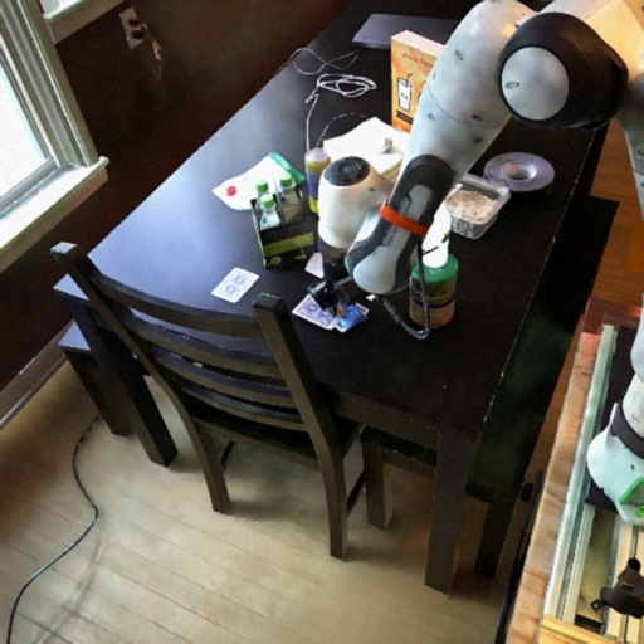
Prompt: Estimate the camera's range to the black wooden chair located at (x=229, y=409). Roughly is fine.
Response: 1.3 meters

Prompt: Can you tell how far the single playing card located at (x=242, y=283) is from the camera? Roughly is fine.
Response: 1.3 meters

Prompt: Distance of the bottle carrier located at (x=288, y=237) from the lens? Roughly is fine.
Response: 1.3 meters

Prompt: The surface at (x=128, y=599) is how far from the camera? Roughly is fine.
Response: 1.7 meters

